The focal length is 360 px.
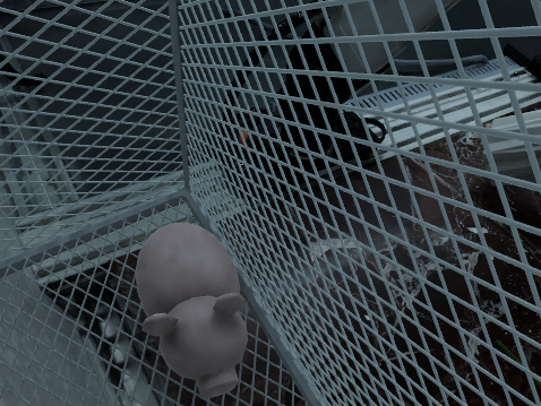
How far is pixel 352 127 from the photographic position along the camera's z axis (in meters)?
0.479

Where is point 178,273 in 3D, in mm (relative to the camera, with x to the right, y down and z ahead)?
(-26, 22, 106)

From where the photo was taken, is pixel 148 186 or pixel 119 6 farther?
pixel 119 6

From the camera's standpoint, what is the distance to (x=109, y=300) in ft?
1.296

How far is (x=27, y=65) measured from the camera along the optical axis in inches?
23.26

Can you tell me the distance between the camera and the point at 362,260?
0.233 ft

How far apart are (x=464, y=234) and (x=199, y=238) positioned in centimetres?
40.5

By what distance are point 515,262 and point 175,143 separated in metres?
0.495

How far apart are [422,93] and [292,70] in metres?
0.617

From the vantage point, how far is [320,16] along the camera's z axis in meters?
0.768

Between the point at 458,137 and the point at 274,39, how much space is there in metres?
0.373

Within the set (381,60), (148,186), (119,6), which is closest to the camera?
(381,60)

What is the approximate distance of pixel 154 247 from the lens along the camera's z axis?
0.114 metres

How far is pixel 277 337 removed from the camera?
12.4 centimetres

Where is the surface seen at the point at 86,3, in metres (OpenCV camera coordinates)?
(-0.287, -0.293, 0.713)

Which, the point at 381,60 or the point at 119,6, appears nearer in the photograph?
the point at 381,60

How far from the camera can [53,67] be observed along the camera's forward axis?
59.2 cm

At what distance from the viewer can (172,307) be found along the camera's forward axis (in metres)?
0.102

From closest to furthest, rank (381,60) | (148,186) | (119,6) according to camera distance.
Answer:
(381,60) < (148,186) < (119,6)

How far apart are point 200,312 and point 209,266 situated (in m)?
0.019

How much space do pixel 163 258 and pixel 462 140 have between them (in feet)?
1.801

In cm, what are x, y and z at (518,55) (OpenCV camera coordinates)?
(46.8, -25.7, 71.0)

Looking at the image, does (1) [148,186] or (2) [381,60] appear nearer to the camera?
(2) [381,60]
